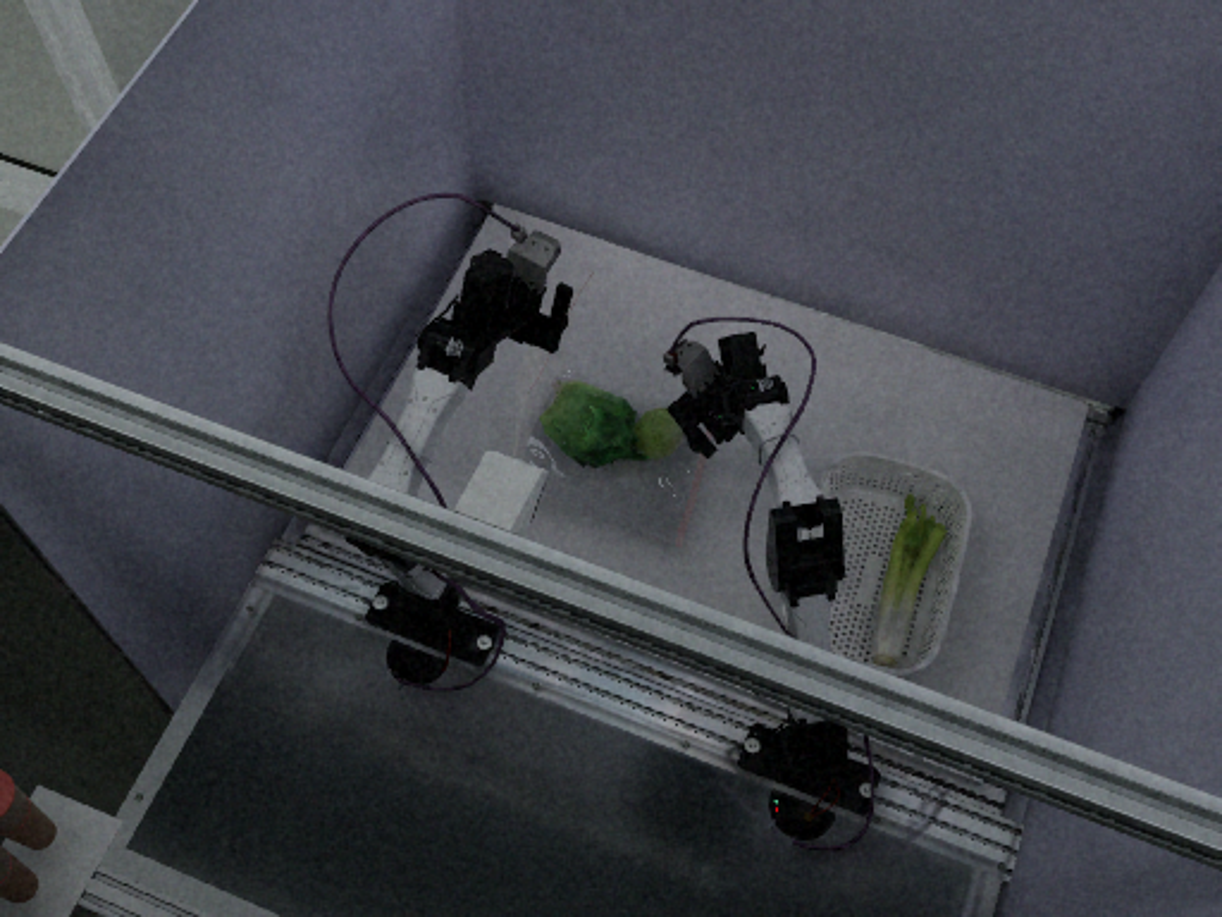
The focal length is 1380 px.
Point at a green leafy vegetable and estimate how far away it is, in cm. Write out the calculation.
Position in the image: (583, 416)
Opposite edges: (546, 409), (634, 444)
Apparent size = √((634 − 546)² + (444 − 409)²) = 95 px
Physical size ≈ 15.6 cm
Distance = focal length × physical size ÷ apparent size = 1380 × 15.6 ÷ 95 = 226.6 cm
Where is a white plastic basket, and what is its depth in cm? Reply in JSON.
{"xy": [848, 495], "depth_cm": 223.8}
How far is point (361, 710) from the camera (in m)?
2.06
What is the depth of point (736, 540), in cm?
220.1
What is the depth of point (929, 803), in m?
2.00
